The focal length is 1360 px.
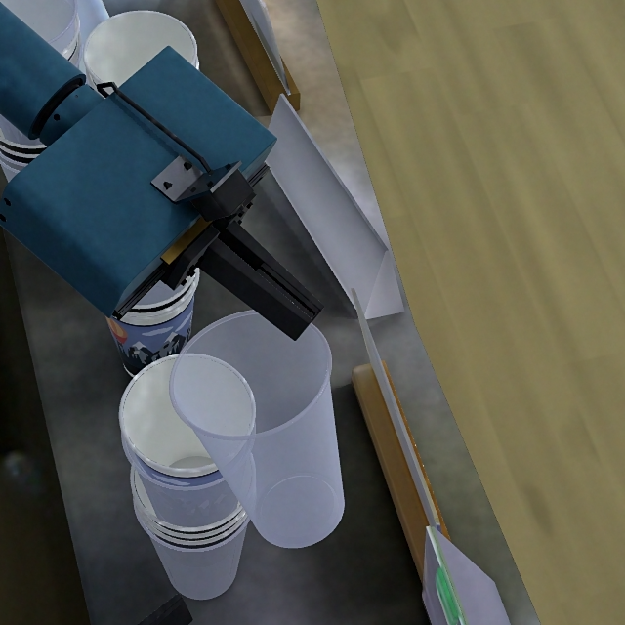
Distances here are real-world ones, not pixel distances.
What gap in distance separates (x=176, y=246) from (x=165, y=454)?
0.31 metres

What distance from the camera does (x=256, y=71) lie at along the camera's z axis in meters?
1.41

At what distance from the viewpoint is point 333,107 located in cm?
141.3

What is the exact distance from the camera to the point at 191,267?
749 millimetres

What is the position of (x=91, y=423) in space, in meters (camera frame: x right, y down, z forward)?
(-0.195, 0.098, 1.201)

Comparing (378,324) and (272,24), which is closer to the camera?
(378,324)

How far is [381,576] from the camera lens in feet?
3.70

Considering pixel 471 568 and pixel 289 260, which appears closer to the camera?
pixel 471 568

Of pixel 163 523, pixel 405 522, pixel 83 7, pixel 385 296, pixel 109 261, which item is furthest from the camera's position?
pixel 83 7

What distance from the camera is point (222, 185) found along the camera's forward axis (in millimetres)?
718

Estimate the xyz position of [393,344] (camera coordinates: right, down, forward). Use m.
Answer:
(0.074, 0.029, 1.254)

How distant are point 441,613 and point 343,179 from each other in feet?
1.62

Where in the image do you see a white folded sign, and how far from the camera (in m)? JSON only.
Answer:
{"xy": [315, 190], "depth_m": 1.295}

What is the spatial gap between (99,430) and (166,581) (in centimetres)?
15.6

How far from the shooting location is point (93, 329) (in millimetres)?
1255

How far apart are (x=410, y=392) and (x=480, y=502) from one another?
12.2 cm

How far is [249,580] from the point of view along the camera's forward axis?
3.685 feet

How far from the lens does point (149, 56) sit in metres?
1.15
